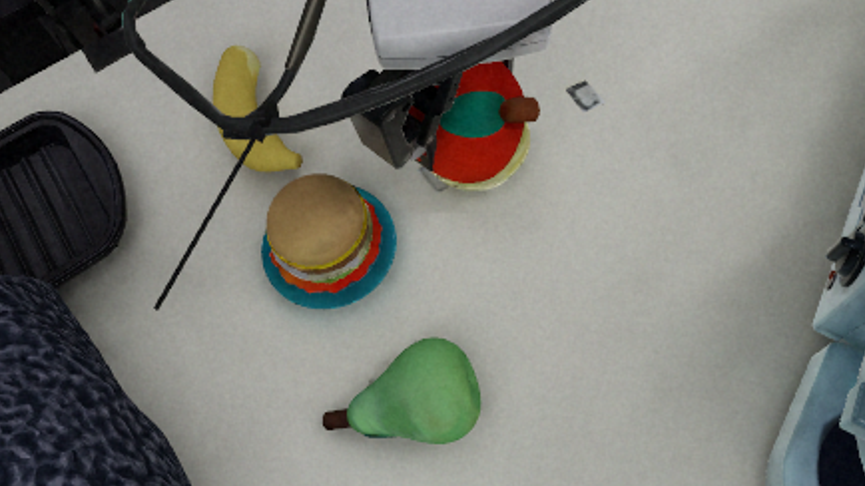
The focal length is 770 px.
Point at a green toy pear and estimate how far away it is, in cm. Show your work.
Position in the image: (413, 403)
Edges: (381, 374), (437, 444)
Size in pixels = sqrt((437 - 381)**2 + (444 - 374)**2) = 90 px
Real size ~ 5.3 cm
Depth = focal length * real size / size in pixels = 770 * 5.3 / 90 = 45.3 cm
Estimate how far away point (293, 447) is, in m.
0.51
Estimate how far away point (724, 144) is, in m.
0.58
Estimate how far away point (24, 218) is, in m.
0.61
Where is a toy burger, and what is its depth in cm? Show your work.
Position in the image: (333, 216)
Edges: (279, 193), (362, 276)
Size in pixels = sqrt((362 - 279)**2 + (276 - 193)**2) = 117 px
Real size ~ 8.2 cm
Depth = focal length * real size / size in pixels = 770 * 8.2 / 117 = 54.0 cm
